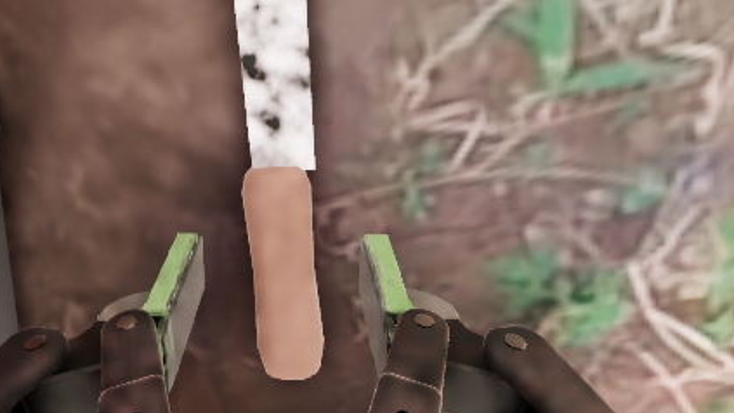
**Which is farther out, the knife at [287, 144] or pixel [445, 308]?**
The knife at [287, 144], by depth.

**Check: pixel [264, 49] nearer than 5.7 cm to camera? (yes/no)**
No

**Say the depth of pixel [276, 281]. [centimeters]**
About 15.8 cm.

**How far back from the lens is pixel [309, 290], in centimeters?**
16.3 cm or so.

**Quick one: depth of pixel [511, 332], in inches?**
4.1 in from the camera.

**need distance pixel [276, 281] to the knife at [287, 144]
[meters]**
About 0.052 m, straight-line.

